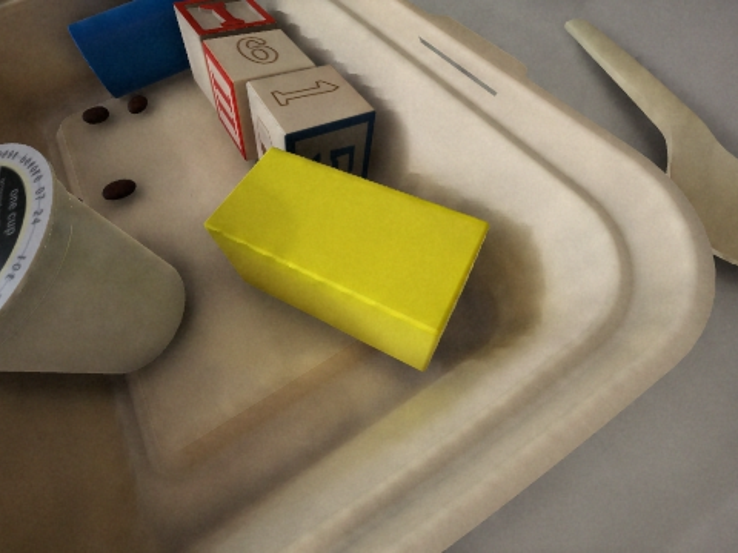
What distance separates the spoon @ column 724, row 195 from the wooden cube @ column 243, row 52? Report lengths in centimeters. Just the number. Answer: 16
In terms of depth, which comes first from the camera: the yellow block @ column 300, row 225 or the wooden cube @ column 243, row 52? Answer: yellow block
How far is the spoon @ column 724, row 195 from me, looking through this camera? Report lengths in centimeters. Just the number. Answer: 12
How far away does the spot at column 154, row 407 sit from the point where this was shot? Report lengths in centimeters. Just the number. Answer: 9
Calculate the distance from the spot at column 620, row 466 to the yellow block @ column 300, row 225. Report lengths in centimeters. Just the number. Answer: 10
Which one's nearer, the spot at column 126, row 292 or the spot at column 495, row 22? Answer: spot at column 126, row 292
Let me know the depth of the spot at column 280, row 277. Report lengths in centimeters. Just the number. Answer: 9
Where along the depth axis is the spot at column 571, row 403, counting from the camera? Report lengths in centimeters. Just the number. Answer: 5
